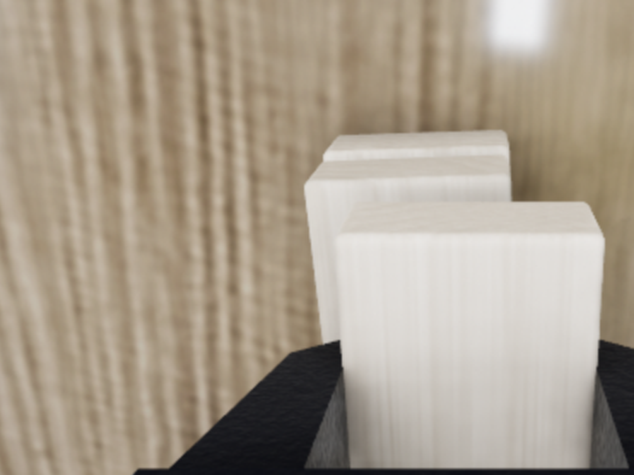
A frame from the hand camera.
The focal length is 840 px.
Operator: 250 mm: is the natural rectangle block at [361, 149] farther than that from the camera? Return a boolean.
Robot: False
Operator: Estimate depth: the point at [516, 195]. (in millimeters) Use a full sentence.
Robot: From the viewpoint of this photo, the point at [516, 195] is 139 mm away.
Operator: Judging from the image, how far is the point at [243, 168] from the point at [364, 147]? (in millimeters) Use a full sentence.
Robot: Measured in 3D, the distance from the point at [243, 168] to the point at [364, 147] is 26 mm.
Operator: What distance is there between the point at [265, 67] and the natural rectangle block at [361, 149]? (in millimeters) Use a full sentence.
Robot: From the point at [265, 67] to the natural rectangle block at [361, 149] it is 24 mm.
Operator: I'd like the distance from the camera to the point at [265, 67]. (in millimeters) Use a full sentence.
Robot: In camera coordinates, the point at [265, 67] has a depth of 141 mm.
